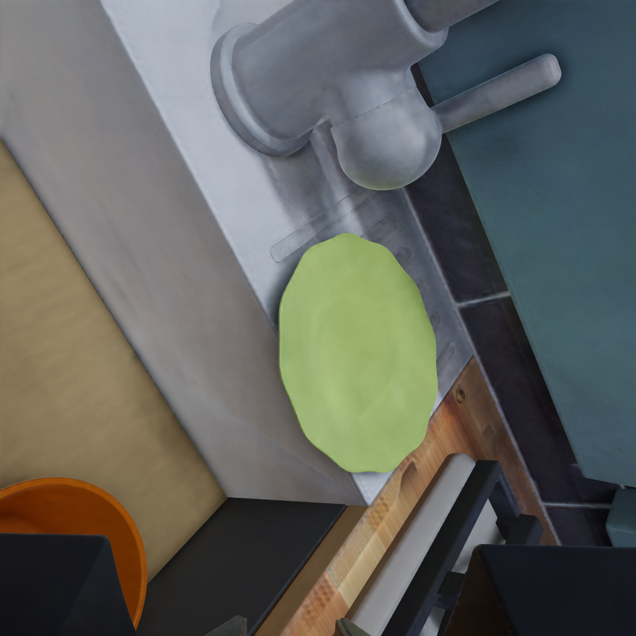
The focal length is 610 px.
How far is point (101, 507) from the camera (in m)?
0.22
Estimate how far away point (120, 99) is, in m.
0.21
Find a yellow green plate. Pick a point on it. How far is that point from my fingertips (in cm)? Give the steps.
Where the fingertips would meet: pixel (291, 632), depth ≈ 14.9 cm
Yellow green plate: pixel (352, 395), depth ≈ 24.1 cm
Ahead = object depth - fingertip depth = 24.1 - 14.9 = 9.2 cm
Right of the fingertips ≈ 2.0 cm
Down from the fingertips ≈ -4.6 cm
Total distance = √(ahead² + right² + down²) = √(9.2² + 2.0² + (-4.6)²) = 10.5 cm
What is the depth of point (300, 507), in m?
0.27
